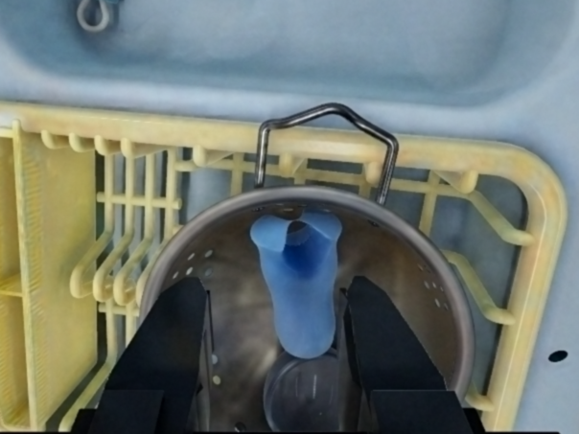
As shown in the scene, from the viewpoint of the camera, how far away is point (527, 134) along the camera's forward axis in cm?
14.4

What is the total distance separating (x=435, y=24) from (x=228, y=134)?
10.0cm

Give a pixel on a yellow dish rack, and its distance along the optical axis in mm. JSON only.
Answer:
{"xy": [18, 209], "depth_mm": 157}

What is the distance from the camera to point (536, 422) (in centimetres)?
16.5

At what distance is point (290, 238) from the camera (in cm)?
15.0

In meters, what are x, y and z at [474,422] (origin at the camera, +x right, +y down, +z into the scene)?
(0.032, 0.036, 0.090)

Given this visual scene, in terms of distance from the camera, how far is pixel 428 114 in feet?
0.481

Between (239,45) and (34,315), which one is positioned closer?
(34,315)

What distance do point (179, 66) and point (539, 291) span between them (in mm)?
144

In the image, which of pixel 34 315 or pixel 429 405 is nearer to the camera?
pixel 429 405

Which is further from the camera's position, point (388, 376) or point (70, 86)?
point (70, 86)

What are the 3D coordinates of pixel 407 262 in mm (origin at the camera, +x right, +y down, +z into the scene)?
(36, 14, 159)

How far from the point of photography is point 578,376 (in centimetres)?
16.0

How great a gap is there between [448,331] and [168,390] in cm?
9.4

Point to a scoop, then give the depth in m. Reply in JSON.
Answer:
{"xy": [309, 295], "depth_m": 0.139}

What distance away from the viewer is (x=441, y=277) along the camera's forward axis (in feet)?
0.468

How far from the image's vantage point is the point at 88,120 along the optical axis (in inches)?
5.79

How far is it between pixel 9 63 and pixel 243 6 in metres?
0.088

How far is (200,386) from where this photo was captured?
0.093 metres
